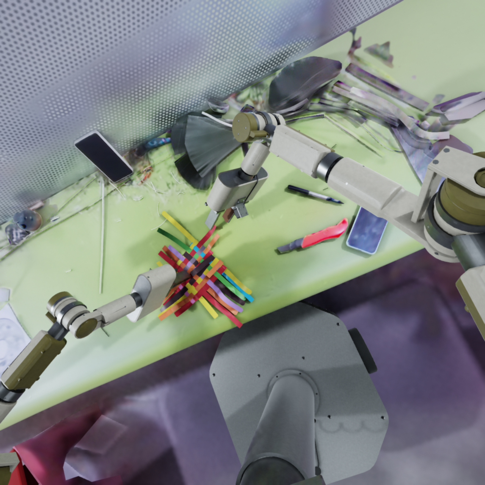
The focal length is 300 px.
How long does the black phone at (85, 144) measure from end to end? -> Best guess, 165 mm.
